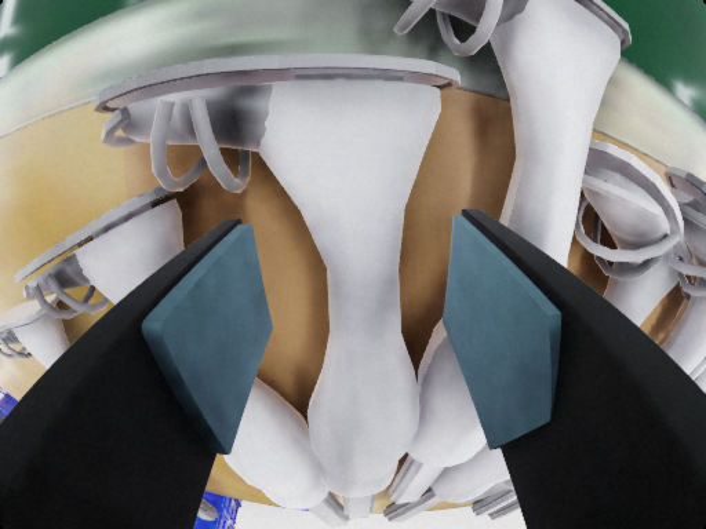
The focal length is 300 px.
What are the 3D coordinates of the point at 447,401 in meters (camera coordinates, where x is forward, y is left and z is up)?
(0.085, -0.029, -0.043)

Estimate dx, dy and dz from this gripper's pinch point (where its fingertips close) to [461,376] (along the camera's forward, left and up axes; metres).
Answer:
(0.011, -0.031, -0.030)

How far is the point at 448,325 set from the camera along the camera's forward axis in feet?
0.22

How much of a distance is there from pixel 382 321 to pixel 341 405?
0.106 feet

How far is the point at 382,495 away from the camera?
0.603ft

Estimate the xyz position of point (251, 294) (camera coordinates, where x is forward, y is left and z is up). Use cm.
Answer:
(6.1, 2.1, -0.6)

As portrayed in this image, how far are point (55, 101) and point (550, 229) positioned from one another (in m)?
0.18

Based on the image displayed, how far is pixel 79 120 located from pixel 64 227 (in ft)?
0.17

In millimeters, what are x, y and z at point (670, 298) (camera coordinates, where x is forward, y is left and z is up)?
(107, -189, -20)

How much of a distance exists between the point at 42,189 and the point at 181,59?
0.326 feet

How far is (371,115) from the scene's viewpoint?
0.06m

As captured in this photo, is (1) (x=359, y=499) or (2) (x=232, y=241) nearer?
(2) (x=232, y=241)

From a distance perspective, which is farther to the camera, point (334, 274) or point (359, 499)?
point (359, 499)

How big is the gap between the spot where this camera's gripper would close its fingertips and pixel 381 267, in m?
0.008

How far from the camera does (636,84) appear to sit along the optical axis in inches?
2.54

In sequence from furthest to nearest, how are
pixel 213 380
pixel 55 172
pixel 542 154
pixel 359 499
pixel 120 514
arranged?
pixel 359 499 → pixel 55 172 → pixel 542 154 → pixel 213 380 → pixel 120 514

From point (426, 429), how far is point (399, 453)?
15 mm

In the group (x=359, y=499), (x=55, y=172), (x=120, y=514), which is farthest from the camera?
(x=359, y=499)

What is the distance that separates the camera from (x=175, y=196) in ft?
0.30

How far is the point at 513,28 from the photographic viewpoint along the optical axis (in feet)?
0.16

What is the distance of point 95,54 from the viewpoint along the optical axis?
0.208 ft

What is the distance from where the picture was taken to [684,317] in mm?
69

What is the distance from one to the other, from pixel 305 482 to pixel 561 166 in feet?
0.52

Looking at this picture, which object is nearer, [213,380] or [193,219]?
[213,380]

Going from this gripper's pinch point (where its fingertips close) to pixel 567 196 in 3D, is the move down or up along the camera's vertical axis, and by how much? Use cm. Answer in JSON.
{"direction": "up", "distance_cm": 2.0}

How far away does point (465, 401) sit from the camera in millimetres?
81

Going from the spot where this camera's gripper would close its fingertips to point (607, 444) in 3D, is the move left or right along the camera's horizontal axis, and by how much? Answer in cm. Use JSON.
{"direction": "right", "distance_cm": 2.4}
